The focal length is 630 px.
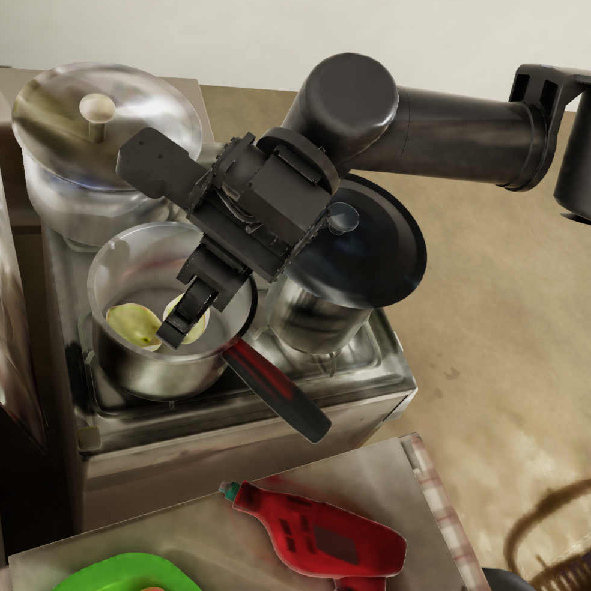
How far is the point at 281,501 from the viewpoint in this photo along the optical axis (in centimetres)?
73.0

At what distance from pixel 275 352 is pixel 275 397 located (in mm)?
198

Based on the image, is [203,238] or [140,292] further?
[140,292]

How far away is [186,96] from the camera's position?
62.93 inches

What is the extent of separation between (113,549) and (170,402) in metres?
0.17

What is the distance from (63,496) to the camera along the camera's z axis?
1.44 meters

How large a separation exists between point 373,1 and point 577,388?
5.068 feet

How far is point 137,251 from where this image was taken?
74.6 centimetres

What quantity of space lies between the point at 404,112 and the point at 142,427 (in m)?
0.48

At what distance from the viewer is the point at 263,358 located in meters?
0.69

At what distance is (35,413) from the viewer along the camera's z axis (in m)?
0.69

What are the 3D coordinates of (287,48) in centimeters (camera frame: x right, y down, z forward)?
(-3.1, -92.8, 235.6)

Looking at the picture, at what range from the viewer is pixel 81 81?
798mm

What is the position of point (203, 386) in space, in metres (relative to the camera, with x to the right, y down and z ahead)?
(-0.107, 0.107, 0.735)

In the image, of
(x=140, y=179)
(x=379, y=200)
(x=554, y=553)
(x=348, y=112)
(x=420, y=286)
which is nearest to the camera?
(x=348, y=112)

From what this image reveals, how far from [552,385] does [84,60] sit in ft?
6.35

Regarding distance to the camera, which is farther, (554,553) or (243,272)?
(554,553)

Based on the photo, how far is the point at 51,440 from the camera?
1.50 m

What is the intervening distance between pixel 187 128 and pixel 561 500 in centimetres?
159.5

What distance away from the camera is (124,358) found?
2.174ft

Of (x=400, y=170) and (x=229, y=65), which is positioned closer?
(x=400, y=170)

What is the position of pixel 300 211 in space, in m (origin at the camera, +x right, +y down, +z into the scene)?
(0.004, -0.065, 0.489)

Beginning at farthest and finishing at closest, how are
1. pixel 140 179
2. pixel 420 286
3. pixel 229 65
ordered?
pixel 229 65 > pixel 420 286 > pixel 140 179
